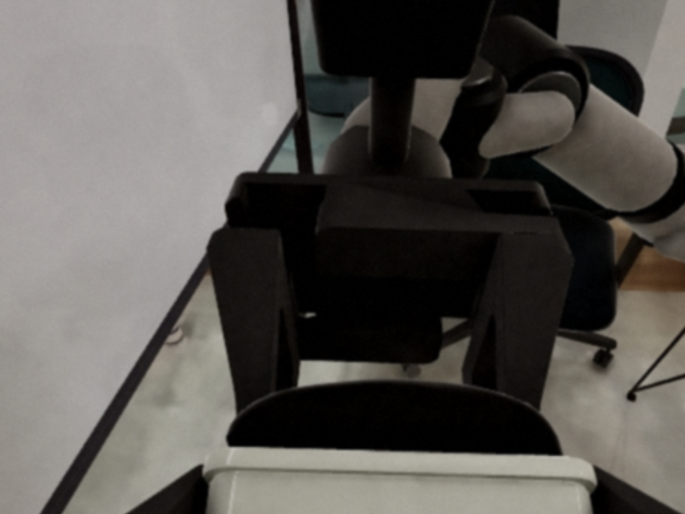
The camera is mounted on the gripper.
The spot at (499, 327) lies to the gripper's right.
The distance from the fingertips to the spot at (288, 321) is eight centimetres.
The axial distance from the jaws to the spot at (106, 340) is twenty-nine centimetres.
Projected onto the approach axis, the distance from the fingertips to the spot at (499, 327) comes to five centimetres.
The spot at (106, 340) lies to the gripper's left.
